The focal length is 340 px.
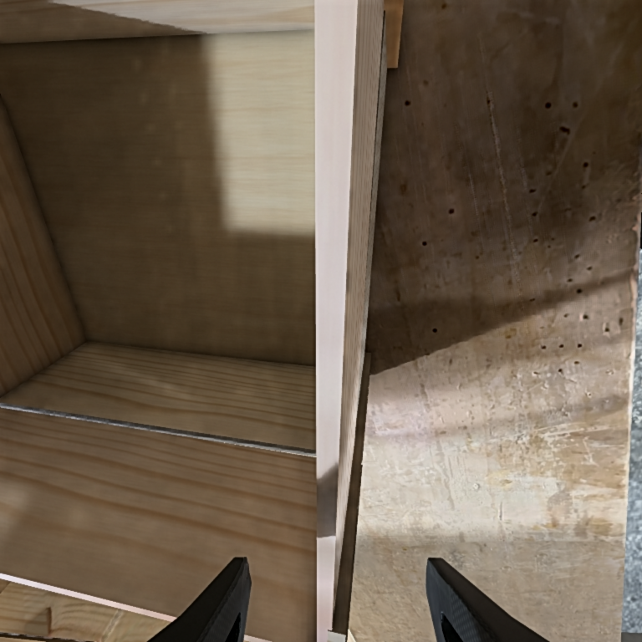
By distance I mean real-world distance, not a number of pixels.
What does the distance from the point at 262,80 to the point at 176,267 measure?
0.182m

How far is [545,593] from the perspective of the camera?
472mm

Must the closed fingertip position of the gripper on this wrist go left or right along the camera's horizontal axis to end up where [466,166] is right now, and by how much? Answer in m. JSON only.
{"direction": "right", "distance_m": 0.105}

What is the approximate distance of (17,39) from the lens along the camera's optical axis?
0.860ft

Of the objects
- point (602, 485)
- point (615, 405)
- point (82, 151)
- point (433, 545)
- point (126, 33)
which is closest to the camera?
point (126, 33)

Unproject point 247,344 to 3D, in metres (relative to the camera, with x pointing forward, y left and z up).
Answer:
(0.363, 0.079, -0.026)

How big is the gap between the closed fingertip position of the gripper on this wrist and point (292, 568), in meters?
0.095

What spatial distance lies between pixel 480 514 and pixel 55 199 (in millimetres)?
593

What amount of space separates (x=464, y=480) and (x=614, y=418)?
16.7cm

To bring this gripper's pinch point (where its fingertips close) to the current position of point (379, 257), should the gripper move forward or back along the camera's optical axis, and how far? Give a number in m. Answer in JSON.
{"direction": "forward", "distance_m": 0.188}

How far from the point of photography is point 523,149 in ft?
0.804

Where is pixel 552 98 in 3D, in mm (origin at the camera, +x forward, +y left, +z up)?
(229, -158, 152)

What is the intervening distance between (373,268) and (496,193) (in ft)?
0.367

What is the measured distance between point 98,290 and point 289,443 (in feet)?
0.896

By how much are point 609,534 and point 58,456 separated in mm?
582

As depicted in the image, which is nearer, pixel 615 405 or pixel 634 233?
pixel 634 233

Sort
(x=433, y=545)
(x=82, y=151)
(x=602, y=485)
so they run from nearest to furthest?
1. (x=82, y=151)
2. (x=602, y=485)
3. (x=433, y=545)

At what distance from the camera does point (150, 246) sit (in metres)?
0.330

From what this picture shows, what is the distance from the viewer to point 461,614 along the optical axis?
0.278 feet

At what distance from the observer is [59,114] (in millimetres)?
289

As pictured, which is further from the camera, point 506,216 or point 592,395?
point 592,395

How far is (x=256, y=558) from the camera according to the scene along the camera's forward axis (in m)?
0.192

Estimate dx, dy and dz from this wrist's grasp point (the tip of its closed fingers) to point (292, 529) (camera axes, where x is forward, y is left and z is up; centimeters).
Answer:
(9.5, 2.3, -4.4)

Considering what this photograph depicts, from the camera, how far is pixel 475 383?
340 millimetres

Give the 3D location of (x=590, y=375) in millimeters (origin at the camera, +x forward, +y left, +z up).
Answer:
(314, -252, -51)

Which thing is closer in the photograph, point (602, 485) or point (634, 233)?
point (634, 233)

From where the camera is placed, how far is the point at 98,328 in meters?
0.391
